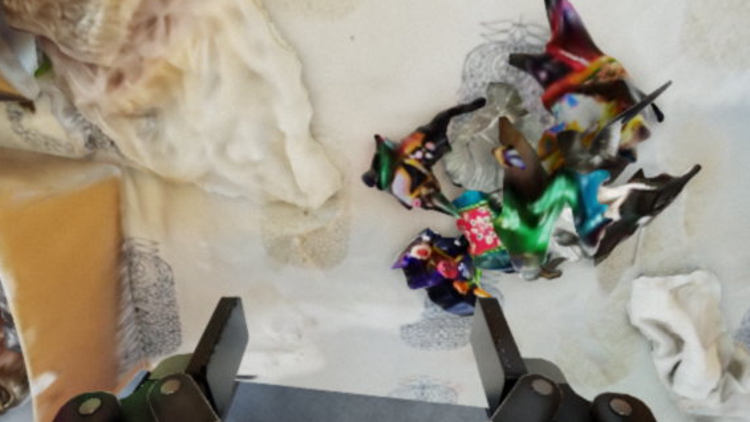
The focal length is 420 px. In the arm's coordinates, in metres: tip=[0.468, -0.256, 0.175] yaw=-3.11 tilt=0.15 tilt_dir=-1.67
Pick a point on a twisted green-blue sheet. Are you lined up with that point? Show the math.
Twisted green-blue sheet: pixel (525, 207)
Going straight down, the gripper lands at: (358, 174)
Offset right in the image ≈ 0.133 m
Offset up in the image ≈ -0.017 m
Image right, in the arm's axes = (cos(yaw), sin(yaw)) = (cos(-3.11), sin(-3.11)) = (-1.000, -0.032)
Image up, in the arm's axes = (-sin(yaw), cos(yaw)) = (0.032, -1.000)
Move = offset right × image right + offset up × image up = 0.133 × (-1.000, -0.032) + (-0.017) × (0.032, -1.000) = (-0.134, 0.013) m
New position = tip + move = (0.468, -0.256) + (-0.134, 0.013) = (0.334, -0.243) m
Distance to move = √((-0.134)² + 0.013²) = 0.135 m
Lined up (within 0.02 m)? 0.135 ≥ 0.02, so no
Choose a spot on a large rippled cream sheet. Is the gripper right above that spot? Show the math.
Large rippled cream sheet: pixel (186, 98)
Going straight down, the gripper lands at: (358, 174)
Offset right in the image ≈ -0.133 m
Offset up in the image ≈ 0.063 m
Image right, in the arm's axes = (cos(yaw), sin(yaw)) = (cos(-3.11), sin(-3.11)) = (-1.000, -0.032)
Image up, in the arm's axes = (-sin(yaw), cos(yaw)) = (0.032, -1.000)
Move = offset right × image right + offset up × image up = -0.133 × (-1.000, -0.032) + 0.063 × (0.032, -1.000) = (0.135, -0.059) m
New position = tip + move = (0.468, -0.256) + (0.135, -0.059) = (0.603, -0.315) m
Distance to move = √(0.135² + (-0.059)²) = 0.147 m
Lined up (within 0.02 m)? 0.147 ≥ 0.02, so no
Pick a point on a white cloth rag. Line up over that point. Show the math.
White cloth rag: pixel (688, 365)
Going straight down, the gripper lands at: (358, 174)
Offset right in the image ≈ 0.341 m
Offset up in the image ≈ -0.197 m
Image right, in the arm's axes = (cos(yaw), sin(yaw)) = (cos(-3.11), sin(-3.11)) = (-1.000, -0.032)
Image up, in the arm's axes = (-sin(yaw), cos(yaw)) = (0.032, -1.000)
Move = offset right × image right + offset up × image up = 0.341 × (-1.000, -0.032) + (-0.197) × (0.032, -1.000) = (-0.347, 0.186) m
New position = tip + move = (0.468, -0.256) + (-0.347, 0.186) = (0.121, -0.070) m
Distance to move = √((-0.347)² + 0.186²) = 0.394 m
Already lined up (within 0.02 m)? 0.394 ≥ 0.02, so no
